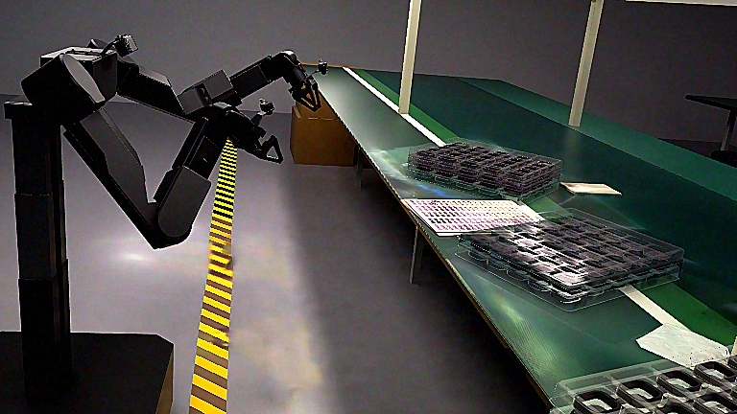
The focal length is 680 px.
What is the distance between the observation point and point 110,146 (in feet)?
4.825

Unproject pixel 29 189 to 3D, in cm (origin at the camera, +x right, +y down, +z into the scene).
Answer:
(-82.4, -4.3, 165.0)

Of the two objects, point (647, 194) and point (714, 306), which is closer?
point (714, 306)

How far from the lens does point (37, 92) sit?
4.611 feet

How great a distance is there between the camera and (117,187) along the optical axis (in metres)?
1.469

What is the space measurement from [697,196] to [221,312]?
1899mm

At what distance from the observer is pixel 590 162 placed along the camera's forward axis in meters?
2.508

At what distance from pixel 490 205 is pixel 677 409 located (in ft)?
3.335

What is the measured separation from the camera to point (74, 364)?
1.996 metres

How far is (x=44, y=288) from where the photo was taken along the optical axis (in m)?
1.727

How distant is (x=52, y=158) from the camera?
172.7cm

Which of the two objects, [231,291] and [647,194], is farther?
[231,291]

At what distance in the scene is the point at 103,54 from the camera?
1641 mm

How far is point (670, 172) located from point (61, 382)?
2.126 m

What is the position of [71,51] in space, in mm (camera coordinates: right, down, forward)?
(-714, -375, 1631)

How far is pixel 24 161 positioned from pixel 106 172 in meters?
0.312

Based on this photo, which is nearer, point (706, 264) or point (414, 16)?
point (706, 264)
